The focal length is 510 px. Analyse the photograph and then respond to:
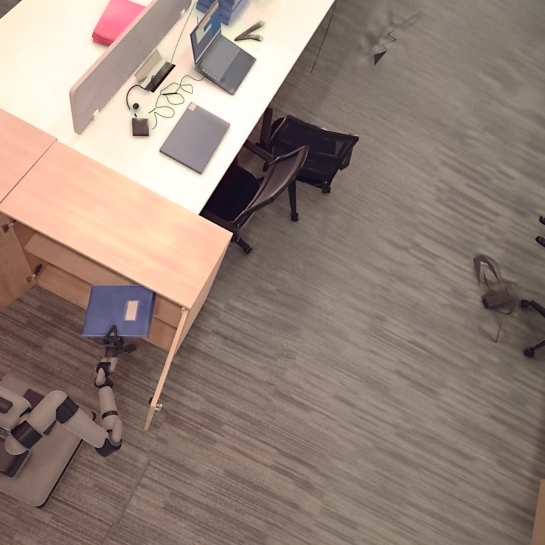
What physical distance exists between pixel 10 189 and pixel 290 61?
176.7 centimetres

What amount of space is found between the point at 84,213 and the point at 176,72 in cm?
108.3

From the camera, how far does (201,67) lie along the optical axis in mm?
2783

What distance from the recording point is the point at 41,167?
7.229ft

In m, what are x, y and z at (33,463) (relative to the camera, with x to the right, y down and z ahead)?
(-1.112, 0.886, 2.368)

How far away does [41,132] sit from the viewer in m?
2.27

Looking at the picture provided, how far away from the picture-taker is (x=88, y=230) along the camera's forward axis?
214.5 cm

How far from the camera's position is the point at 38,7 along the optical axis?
272.2 centimetres

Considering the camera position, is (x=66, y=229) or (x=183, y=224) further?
(x=183, y=224)

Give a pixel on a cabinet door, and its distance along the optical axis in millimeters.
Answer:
[149,419], 2276 millimeters

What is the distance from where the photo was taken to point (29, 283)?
2.75m

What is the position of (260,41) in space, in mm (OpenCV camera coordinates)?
(-70, -1380, 3042)

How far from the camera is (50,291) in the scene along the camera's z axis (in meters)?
2.88

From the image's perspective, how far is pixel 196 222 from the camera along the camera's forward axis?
229.2 centimetres

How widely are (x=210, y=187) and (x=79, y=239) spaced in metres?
0.72

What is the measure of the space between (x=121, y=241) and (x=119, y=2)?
1.50 meters

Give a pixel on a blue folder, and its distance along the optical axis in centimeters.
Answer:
[137, 299], 229.7 centimeters

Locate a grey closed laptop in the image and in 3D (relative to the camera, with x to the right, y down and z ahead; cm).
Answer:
(194, 141), at (-39.9, -67.4, 261.3)

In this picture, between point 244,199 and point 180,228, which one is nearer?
point 180,228

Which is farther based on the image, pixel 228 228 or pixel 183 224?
pixel 228 228
